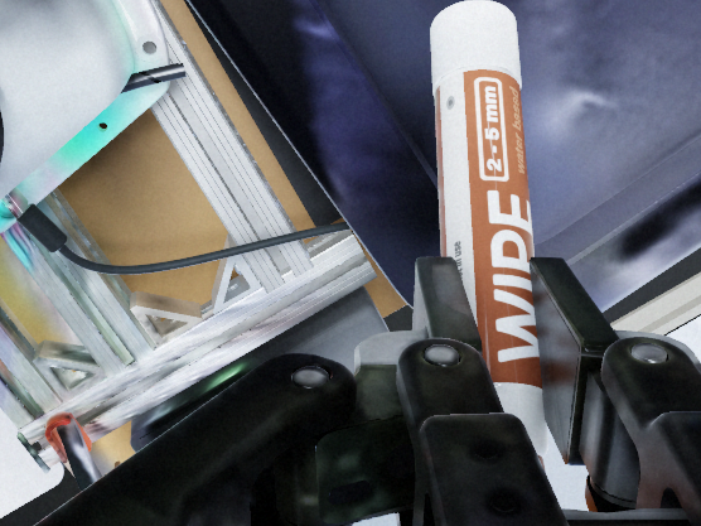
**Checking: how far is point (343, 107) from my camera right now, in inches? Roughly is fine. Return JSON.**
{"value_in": 16}

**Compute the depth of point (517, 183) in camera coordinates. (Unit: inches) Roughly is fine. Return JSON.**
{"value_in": 7}

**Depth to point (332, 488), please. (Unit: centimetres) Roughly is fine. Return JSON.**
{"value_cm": 12}

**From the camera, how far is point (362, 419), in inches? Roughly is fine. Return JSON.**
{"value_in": 5}

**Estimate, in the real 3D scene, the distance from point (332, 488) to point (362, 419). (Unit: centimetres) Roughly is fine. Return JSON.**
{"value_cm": 1}

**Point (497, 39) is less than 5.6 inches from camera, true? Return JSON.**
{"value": false}

